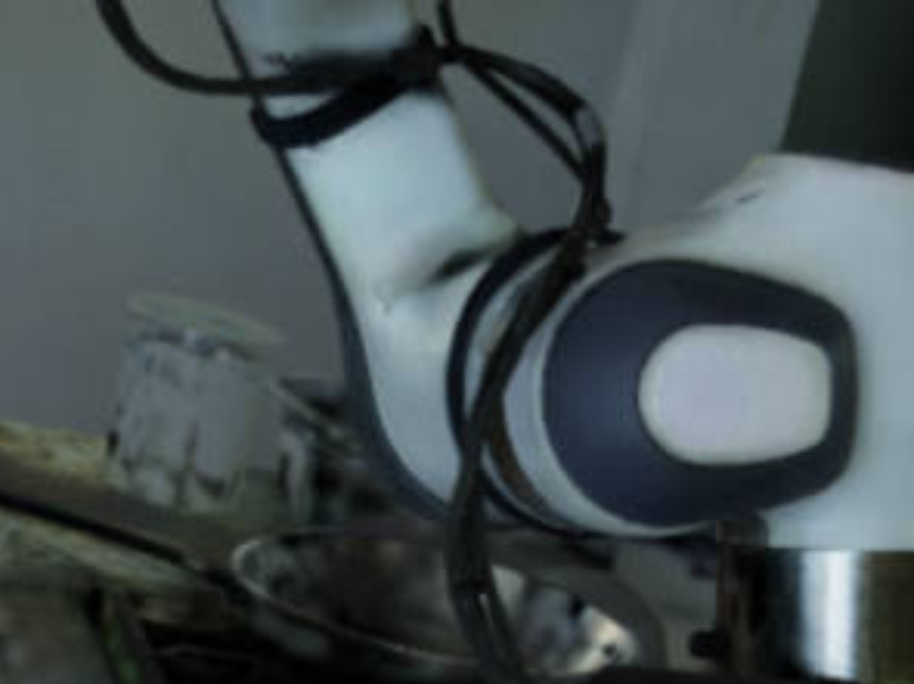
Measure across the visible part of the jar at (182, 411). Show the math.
Actual size ~ 12.3 cm
Endpoints: (160, 503), (210, 303)
Size in the image = sqrt((210 - 160)**2 + (503 - 303)**2) = 206 px
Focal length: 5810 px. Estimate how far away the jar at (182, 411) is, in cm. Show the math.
Depth = focal length * actual size / size in the image = 5810 * 12.3 / 206 = 346.9 cm
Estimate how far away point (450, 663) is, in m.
2.826
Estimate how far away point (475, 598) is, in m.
1.828
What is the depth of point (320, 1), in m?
1.905
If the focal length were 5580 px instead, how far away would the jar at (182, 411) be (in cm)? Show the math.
Depth = focal length * actual size / size in the image = 5580 * 12.3 / 206 = 333.2 cm
